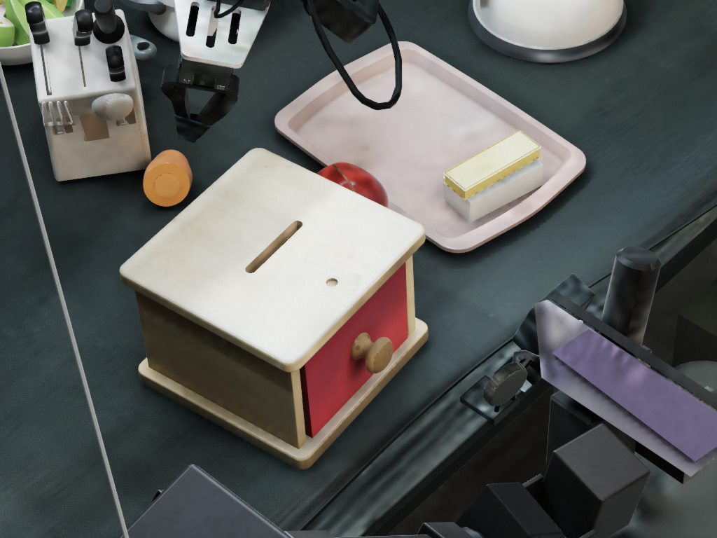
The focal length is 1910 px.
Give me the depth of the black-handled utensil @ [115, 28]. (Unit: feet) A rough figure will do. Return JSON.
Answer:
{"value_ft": 5}
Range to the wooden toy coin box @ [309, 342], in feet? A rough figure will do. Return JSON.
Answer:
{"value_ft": 4}
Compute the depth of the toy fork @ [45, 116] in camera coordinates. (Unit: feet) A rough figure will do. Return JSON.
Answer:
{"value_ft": 5}
